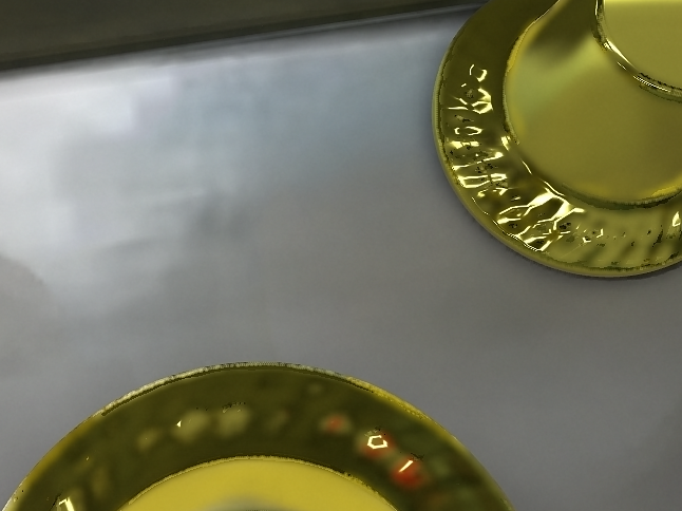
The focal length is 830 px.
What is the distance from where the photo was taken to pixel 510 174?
0.845ft

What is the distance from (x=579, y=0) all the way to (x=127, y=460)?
165mm

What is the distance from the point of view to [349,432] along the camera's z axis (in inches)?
5.60

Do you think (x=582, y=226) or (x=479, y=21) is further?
(x=479, y=21)

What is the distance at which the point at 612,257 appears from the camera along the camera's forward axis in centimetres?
25.8

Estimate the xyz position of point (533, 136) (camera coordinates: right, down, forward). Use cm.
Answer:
(5.5, -3.4, 24.8)

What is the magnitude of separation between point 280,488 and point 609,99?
0.511 feet

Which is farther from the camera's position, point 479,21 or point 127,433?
point 479,21

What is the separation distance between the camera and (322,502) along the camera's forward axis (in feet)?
0.34

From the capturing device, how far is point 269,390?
147mm

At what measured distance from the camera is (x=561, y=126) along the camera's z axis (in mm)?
238

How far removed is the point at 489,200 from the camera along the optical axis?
26.0cm

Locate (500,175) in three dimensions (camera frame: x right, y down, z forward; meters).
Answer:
(0.048, -0.024, 0.258)

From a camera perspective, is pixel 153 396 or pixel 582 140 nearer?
pixel 153 396

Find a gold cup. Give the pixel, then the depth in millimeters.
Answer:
(564, 89), 230 millimeters

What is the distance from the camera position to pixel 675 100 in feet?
0.70

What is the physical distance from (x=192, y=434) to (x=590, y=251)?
158mm

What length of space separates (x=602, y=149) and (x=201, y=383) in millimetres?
139
